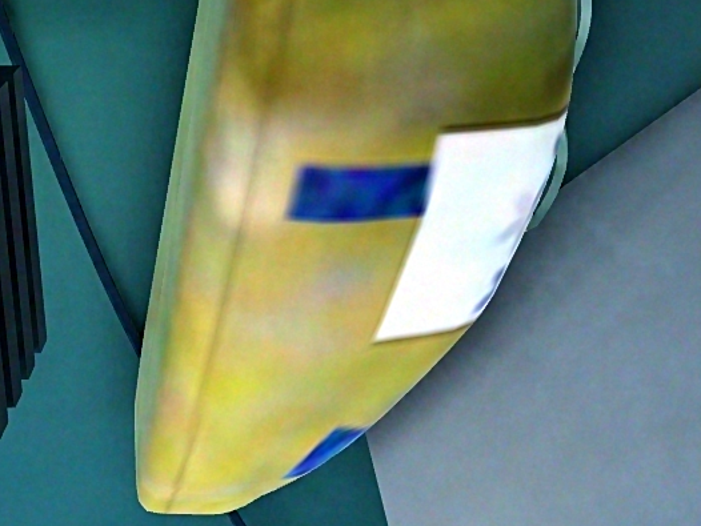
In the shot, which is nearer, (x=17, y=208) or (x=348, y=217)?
(x=17, y=208)

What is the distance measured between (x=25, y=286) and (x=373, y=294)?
56mm

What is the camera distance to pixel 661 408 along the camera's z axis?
0.149 meters

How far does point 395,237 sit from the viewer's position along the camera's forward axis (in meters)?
0.142

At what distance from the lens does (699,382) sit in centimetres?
14.8

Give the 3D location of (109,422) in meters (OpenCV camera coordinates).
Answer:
(-0.030, 0.020, 0.187)

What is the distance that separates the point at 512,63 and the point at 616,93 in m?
0.037

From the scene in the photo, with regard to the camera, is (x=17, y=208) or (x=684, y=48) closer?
(x=17, y=208)

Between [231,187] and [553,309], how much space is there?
0.047 m

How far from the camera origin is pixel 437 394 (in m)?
0.169

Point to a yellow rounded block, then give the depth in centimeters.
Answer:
(312,100), 12.9 centimeters

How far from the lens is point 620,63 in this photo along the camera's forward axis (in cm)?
16.7

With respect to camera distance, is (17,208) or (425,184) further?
(425,184)

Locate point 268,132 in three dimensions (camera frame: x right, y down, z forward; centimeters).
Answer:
(-0.7, -1.1, 13.1)

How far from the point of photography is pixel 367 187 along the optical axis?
136 millimetres

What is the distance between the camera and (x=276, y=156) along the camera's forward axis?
132mm

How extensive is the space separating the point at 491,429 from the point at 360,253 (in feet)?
0.102

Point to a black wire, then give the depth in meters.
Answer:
[73, 204], 0.166 meters

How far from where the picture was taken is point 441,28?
0.129 m
